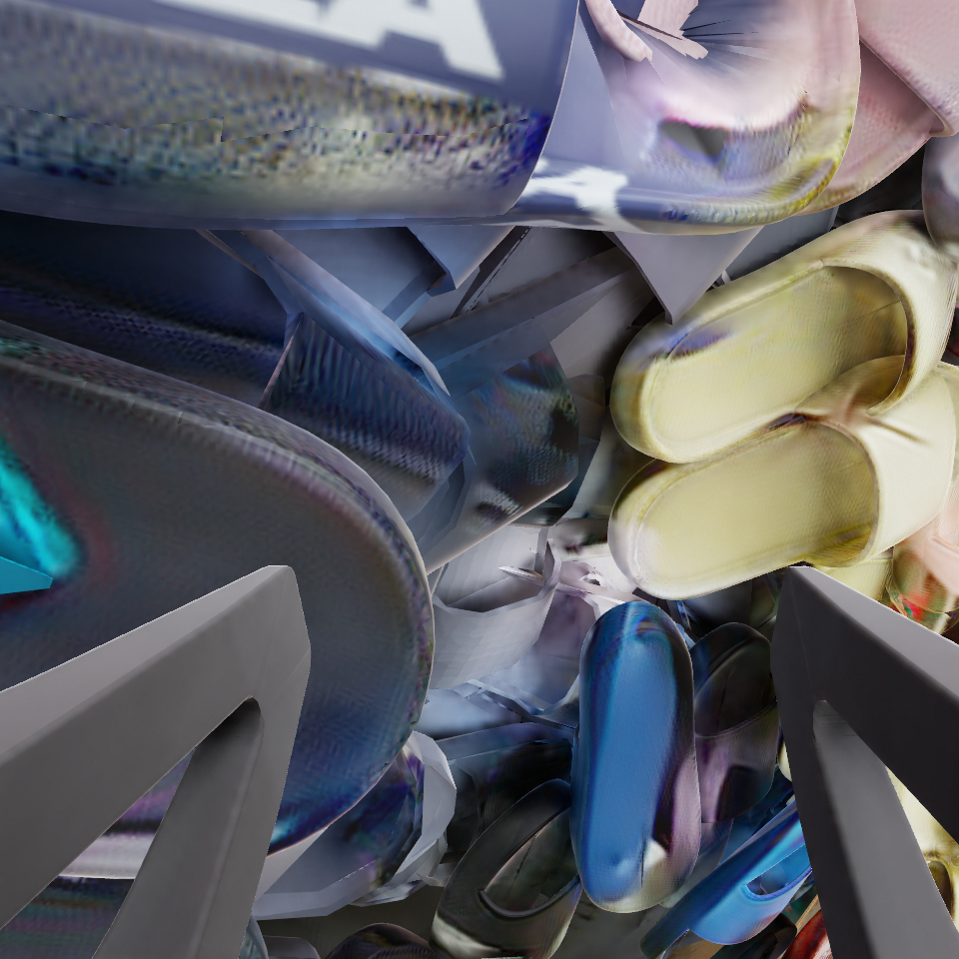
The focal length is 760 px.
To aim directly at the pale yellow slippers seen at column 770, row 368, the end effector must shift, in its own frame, down.
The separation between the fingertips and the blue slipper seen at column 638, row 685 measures 13.7 in.
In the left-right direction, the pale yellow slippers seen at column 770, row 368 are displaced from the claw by 4.4 in right.
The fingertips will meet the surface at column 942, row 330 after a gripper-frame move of 8.0 in right, 2.9 in down and 12.5 in forward.
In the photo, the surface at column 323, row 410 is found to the left of the gripper.
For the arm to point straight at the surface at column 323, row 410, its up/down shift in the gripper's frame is 0.8 in down.
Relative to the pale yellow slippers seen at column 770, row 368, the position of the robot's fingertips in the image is lower.
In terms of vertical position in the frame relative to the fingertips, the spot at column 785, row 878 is further down.
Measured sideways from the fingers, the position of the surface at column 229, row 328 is 3.2 in left.
